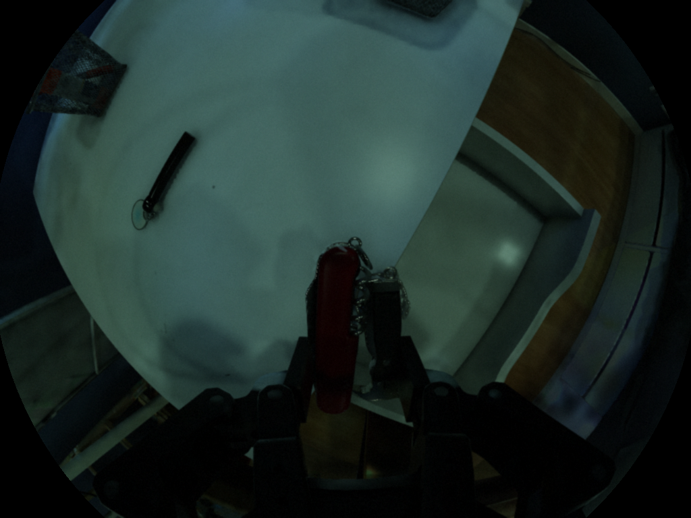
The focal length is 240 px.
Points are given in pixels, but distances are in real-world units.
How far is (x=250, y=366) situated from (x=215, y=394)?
107 mm

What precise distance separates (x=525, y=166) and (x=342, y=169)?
19.3cm

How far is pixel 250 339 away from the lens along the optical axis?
0.512 feet

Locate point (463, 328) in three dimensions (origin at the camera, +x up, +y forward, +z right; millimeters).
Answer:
(-91, 282, 153)

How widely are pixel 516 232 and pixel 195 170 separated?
34.6 cm

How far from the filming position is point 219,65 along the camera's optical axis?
5.15 inches

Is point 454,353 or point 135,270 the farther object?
point 454,353

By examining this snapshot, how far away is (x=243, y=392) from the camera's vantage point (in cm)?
16.5

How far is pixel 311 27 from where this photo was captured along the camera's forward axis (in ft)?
0.394

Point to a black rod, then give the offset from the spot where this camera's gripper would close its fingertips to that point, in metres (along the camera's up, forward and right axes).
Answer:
[137,214], offset (0.084, 0.037, -0.182)

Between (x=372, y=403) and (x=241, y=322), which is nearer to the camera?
(x=241, y=322)

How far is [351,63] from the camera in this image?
0.123 m

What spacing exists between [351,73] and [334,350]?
15.9 cm

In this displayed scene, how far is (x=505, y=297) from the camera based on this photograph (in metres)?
0.269

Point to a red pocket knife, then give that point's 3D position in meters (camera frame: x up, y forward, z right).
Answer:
[343, 340], at (-0.035, 0.099, -0.001)

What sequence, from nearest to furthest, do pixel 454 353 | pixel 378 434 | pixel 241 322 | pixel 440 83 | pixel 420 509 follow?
pixel 420 509, pixel 440 83, pixel 241 322, pixel 454 353, pixel 378 434

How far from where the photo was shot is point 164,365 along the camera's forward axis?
175 millimetres

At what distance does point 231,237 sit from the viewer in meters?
0.147

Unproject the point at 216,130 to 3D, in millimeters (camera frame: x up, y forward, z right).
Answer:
(90, 138, -90)
